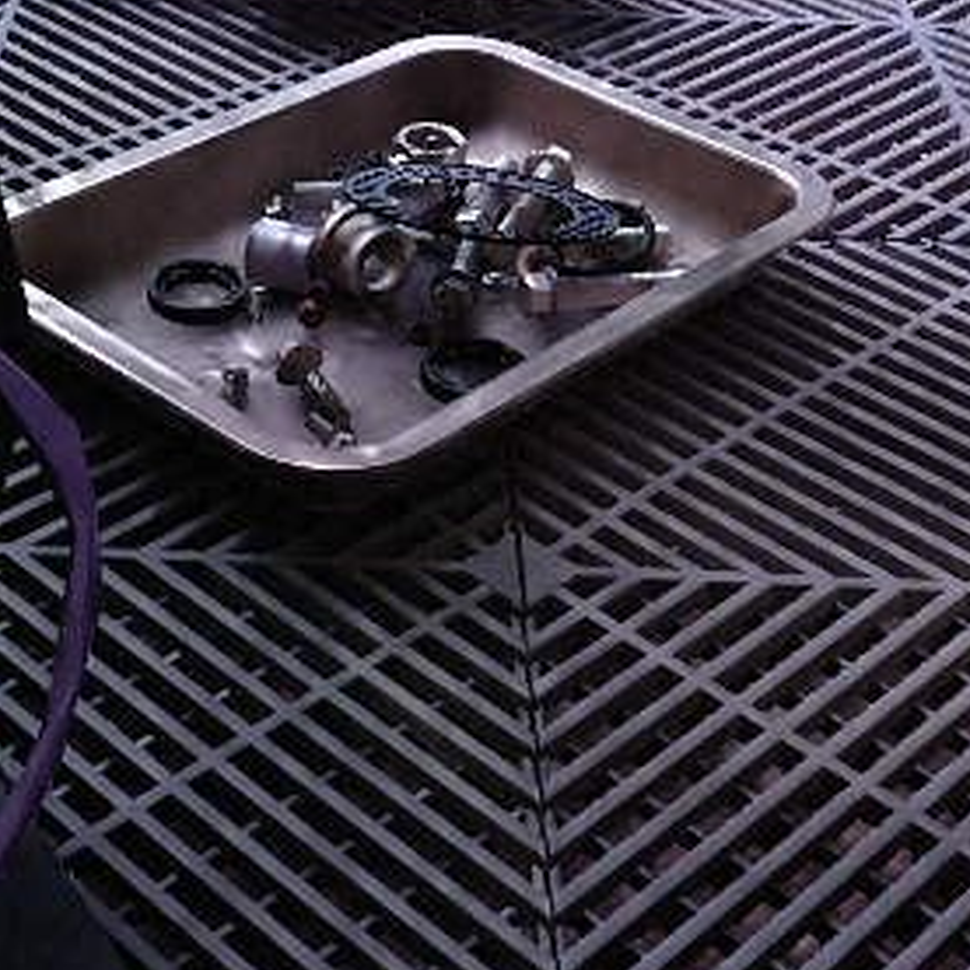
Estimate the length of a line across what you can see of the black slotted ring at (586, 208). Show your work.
Real span ≈ 9.5 cm
Opposite edges: (339, 186), (619, 221)
Span in the image = √((619 − 339)² + (221 − 186)²) = 282 px
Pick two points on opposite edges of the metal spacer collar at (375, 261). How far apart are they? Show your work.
Real span ≈ 3.4 cm
Opposite edges: (319, 233), (409, 278)
Span in the image = √((409 − 319)² + (278 − 233)²) = 101 px
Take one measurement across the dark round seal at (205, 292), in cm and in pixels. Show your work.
Real span ≈ 3.3 cm
Opposite edges: (147, 292), (247, 292)
Span in the image = 247 − 147 = 100 px
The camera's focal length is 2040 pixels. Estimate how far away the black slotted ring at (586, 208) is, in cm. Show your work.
Distance = focal length × real span ÷ span in the image = 2040 × 9.5 ÷ 282 = 68.7 cm
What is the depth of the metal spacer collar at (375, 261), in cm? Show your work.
Distance = focal length × real span ÷ span in the image = 2040 × 3.4 ÷ 101 = 68.7 cm
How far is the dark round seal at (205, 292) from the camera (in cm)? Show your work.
Distance = focal length × real span ÷ span in the image = 2040 × 3.3 ÷ 100 = 67.3 cm
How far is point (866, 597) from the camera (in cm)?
57.4
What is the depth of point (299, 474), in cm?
55.2
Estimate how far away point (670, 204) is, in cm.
73.7
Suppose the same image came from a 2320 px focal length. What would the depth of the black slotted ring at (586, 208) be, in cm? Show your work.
Distance = focal length × real span ÷ span in the image = 2320 × 9.5 ÷ 282 = 78.2 cm
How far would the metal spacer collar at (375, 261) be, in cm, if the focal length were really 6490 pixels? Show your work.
Distance = focal length × real span ÷ span in the image = 6490 × 3.4 ÷ 101 = 218.5 cm
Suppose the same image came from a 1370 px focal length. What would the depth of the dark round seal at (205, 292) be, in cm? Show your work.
Distance = focal length × real span ÷ span in the image = 1370 × 3.3 ÷ 100 = 45.2 cm
